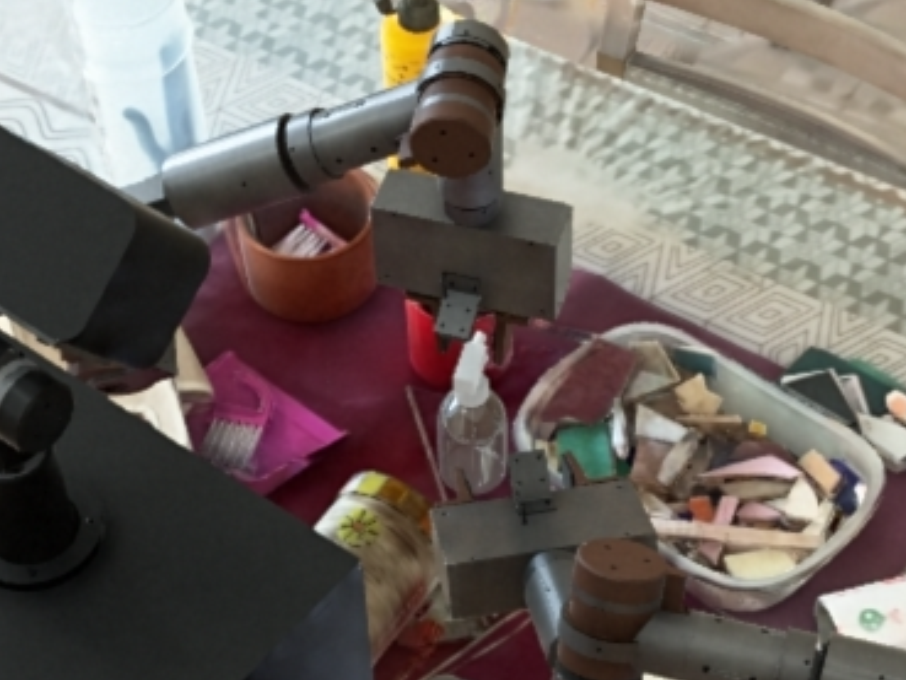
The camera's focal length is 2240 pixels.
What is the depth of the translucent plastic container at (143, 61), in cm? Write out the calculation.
Actual size ≈ 9.5 cm
Edges: (86, 79), (190, 48)
Apparent size = √((190 − 86)² + (79 − 48)²) = 109 px
Distance = focal length × actual size ÷ apparent size = 2240 × 9.5 ÷ 109 = 195.2 cm
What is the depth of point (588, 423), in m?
1.883
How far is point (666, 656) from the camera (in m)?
1.347
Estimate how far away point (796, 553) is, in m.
1.807
